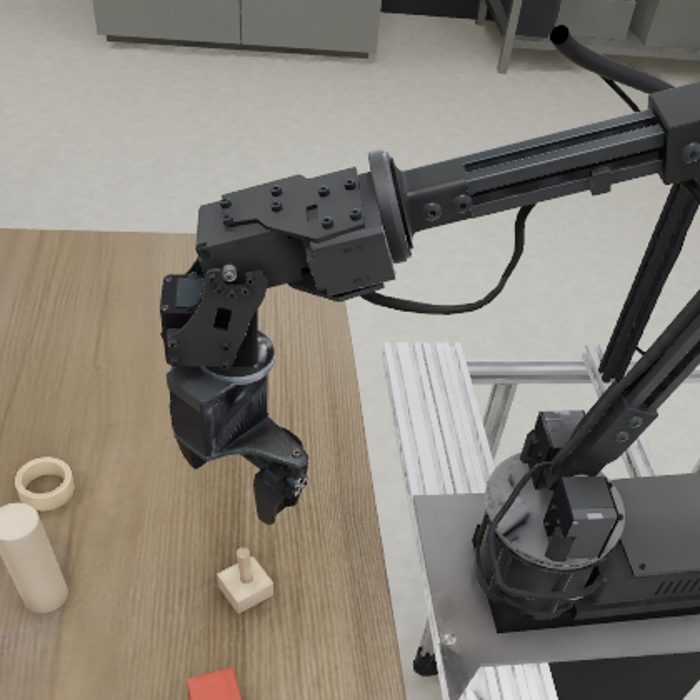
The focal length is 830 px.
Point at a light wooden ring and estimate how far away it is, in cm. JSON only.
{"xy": [67, 487], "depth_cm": 64.4}
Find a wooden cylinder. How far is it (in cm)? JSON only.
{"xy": [32, 575], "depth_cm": 55.2}
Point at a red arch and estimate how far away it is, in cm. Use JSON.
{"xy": [217, 695], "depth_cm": 53.1}
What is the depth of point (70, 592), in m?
0.600
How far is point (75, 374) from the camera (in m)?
0.741
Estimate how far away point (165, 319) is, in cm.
39.0
